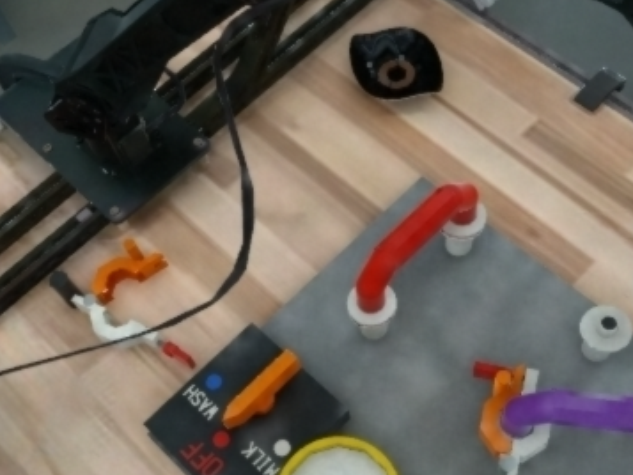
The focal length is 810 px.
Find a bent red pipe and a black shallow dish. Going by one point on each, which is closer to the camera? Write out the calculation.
Bent red pipe: at (373, 303), depth ≈ 63.1 cm
Black shallow dish: at (403, 38), depth ≈ 81.8 cm
Comparison: 63.1 < 81.8
Closer: bent red pipe
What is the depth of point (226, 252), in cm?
75.9
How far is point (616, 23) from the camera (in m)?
1.835
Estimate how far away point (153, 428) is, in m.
0.658
